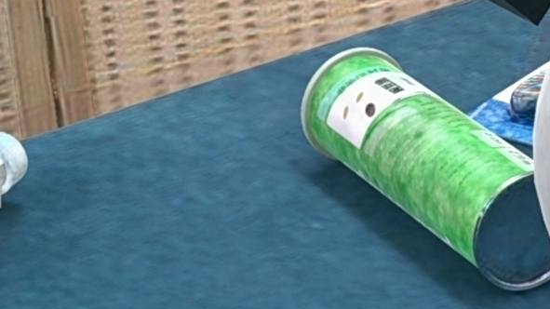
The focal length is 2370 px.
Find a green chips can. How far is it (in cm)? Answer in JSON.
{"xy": [364, 99], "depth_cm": 135.4}
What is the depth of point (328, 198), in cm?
137.5
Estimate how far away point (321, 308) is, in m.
1.26
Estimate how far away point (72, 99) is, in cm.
207.6
